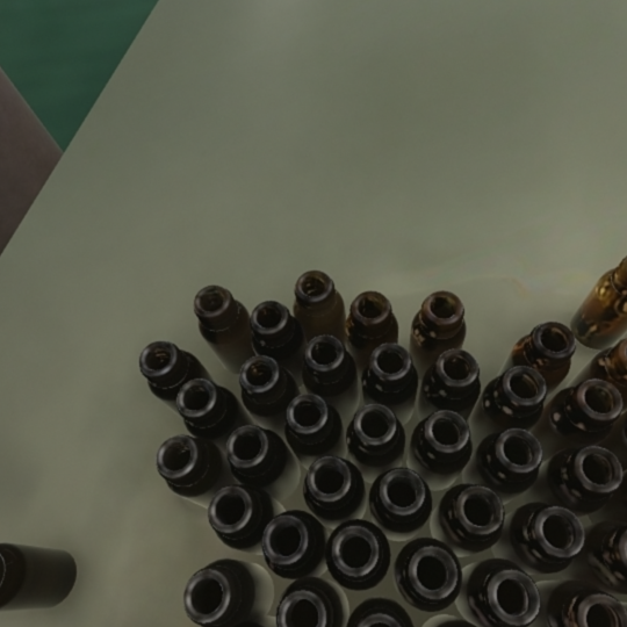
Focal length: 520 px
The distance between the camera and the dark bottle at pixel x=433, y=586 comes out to 6.7 inches.
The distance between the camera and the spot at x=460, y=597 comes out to 7.4 inches.
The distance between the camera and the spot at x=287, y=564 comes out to 6.7 inches.
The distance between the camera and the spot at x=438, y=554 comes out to 6.4 inches.
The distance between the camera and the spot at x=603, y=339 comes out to 9.3 inches.
